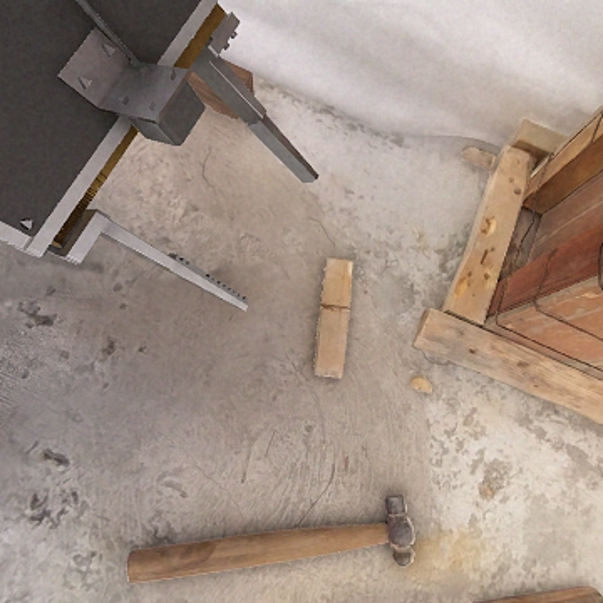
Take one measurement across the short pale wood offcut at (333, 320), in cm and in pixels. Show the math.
Physical size ≈ 15.9 cm
Edges: (327, 376), (340, 259)
Apparent size = sqrt((340 - 327)^2 + (376 - 259)^2) = 118 px
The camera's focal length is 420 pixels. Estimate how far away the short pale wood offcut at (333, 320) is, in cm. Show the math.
Depth = focal length * physical size / apparent size = 420 * 15.9 / 118 = 56.6 cm
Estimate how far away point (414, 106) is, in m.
0.657
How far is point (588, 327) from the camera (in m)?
0.438
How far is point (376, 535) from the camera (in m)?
0.500
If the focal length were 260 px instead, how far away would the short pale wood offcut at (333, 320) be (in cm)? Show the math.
Depth = focal length * physical size / apparent size = 260 * 15.9 / 118 = 35.0 cm
